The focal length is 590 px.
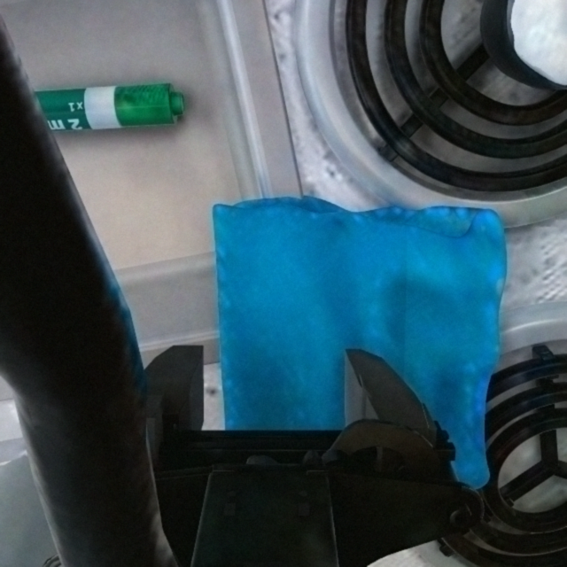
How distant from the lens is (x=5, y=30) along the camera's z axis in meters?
0.02

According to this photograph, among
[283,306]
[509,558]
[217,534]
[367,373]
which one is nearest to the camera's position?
[217,534]

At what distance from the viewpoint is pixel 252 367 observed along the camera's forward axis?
0.722ft

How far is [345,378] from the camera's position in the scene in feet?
0.64

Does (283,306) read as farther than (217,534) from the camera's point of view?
Yes

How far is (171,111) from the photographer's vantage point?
0.25 meters

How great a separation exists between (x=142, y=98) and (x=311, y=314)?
0.12 metres

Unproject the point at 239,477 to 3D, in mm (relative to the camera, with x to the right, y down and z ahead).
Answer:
(-10, 44, 135)

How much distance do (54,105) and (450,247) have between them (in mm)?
172

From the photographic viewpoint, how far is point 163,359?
0.19 m

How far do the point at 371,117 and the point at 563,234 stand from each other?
0.09 metres

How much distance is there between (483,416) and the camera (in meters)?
0.20

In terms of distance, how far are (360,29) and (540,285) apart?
0.12 meters

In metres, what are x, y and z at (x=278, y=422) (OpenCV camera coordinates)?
(-0.002, 0.054, 0.229)

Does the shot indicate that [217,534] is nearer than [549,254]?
Yes

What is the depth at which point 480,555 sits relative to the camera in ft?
0.78

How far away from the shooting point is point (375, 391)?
0.546ft

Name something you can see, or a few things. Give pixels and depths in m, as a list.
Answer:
- green marker [74,111]: 0.249 m
